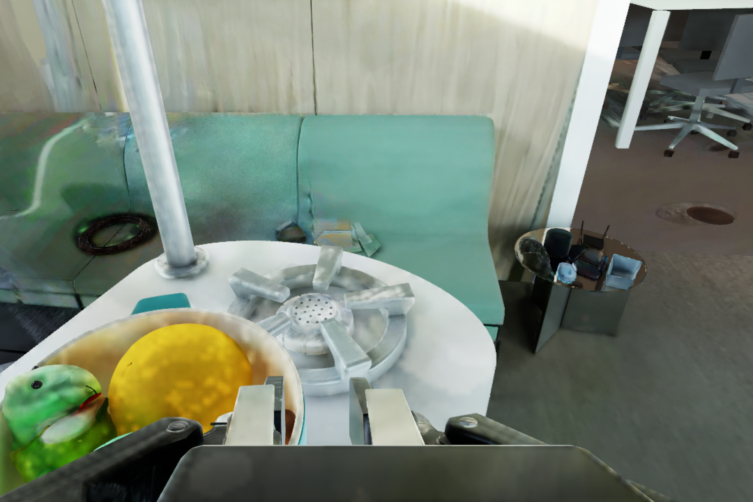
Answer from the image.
**What planar nudge makes the fingers point straight at the surface at (x=194, y=252)? No need to be exact.**
10 cm left; 4 cm up.

**With 3 cm more along my pointing direction, would I still be short of the surface at (x=77, y=395)? Answer yes or no.**
No.

**Check whether the surface at (x=44, y=393) sits less than 20 cm away from the jaw tips. Answer yes or no.**
Yes.

**Looking at the gripper, is the surface at (x=77, y=395) off to its left or its right?**
Left.

**What's the along-axis gap between the gripper tips and the surface at (x=194, y=252)? No need to be exact.**
26 cm.

